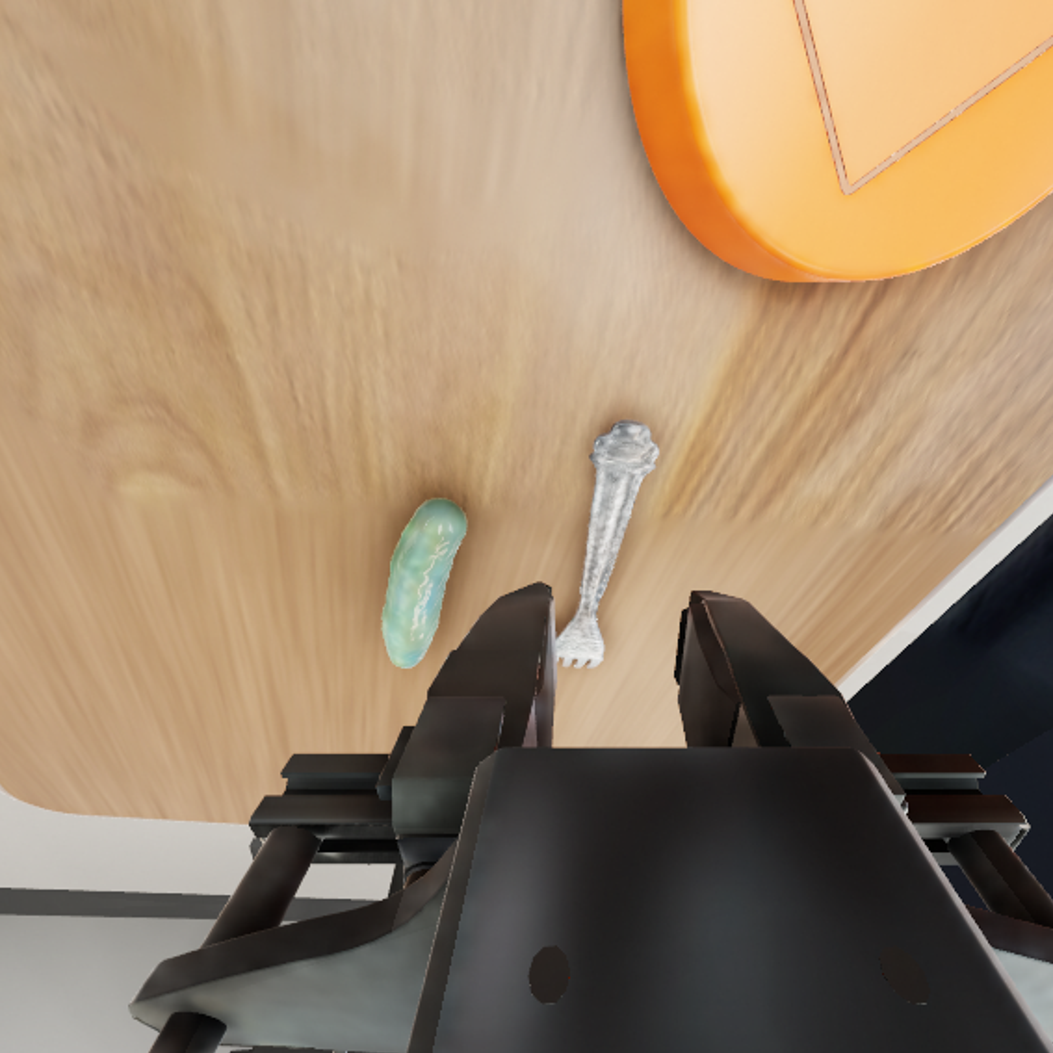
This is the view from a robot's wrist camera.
Q1. how far away is the grey fork from the camera in this shot
A1. 138 millimetres

Q2. Find the true width of the green cucumber.
A2. 18 millimetres

Q3. Looking at this photo, what's the depth of the green cucumber?
A3. 145 millimetres

